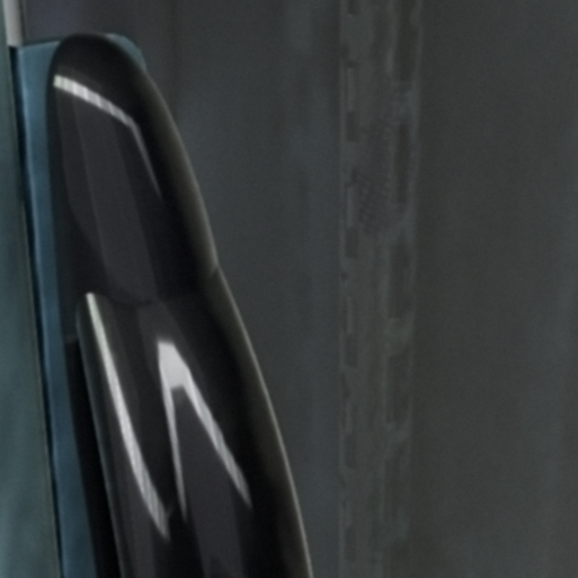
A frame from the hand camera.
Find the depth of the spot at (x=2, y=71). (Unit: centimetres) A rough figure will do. 15 cm
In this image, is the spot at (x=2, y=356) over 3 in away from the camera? yes
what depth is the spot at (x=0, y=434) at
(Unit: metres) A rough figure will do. 0.16 m
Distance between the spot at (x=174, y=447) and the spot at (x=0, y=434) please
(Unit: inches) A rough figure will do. 1 in
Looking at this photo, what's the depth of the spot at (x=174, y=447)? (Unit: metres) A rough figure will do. 0.14 m
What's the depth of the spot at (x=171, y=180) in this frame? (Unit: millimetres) 143 mm
